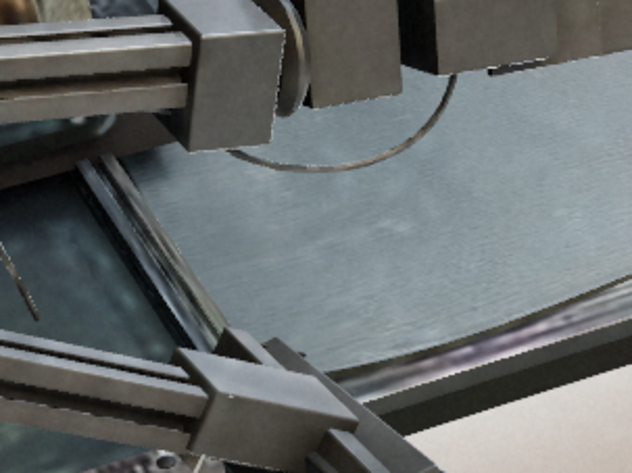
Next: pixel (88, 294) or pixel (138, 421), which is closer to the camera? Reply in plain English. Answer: Pixel (138, 421) is in front.
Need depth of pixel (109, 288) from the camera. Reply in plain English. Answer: I'd say 1113 millimeters.
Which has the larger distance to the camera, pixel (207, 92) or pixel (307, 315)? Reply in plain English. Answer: Looks like pixel (307, 315).
